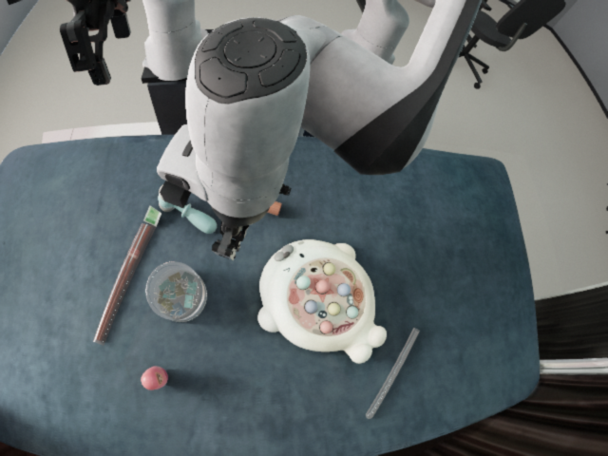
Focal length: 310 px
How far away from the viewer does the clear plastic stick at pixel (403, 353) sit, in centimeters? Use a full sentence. Looking through the camera, the clear plastic stick at pixel (403, 353) is about 55.7 cm away.
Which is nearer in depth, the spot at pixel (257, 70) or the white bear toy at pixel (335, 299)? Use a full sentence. Weighing the spot at pixel (257, 70) against the white bear toy at pixel (335, 299) for camera distance, the nearer is the spot at pixel (257, 70).
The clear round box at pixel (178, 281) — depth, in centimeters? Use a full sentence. In this image, the depth of the clear round box at pixel (178, 281) is roughly 46.8 cm.
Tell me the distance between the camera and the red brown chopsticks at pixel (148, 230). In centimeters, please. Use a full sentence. From where the picture was taken, the red brown chopsticks at pixel (148, 230) are about 53.8 cm away.
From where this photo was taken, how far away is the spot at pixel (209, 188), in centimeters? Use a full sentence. The camera sees the spot at pixel (209, 188) at a depth of 26.5 cm.
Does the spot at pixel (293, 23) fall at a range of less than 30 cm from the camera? yes
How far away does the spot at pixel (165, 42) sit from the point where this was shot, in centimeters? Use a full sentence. The spot at pixel (165, 42) has a depth from the camera of 55.5 cm.
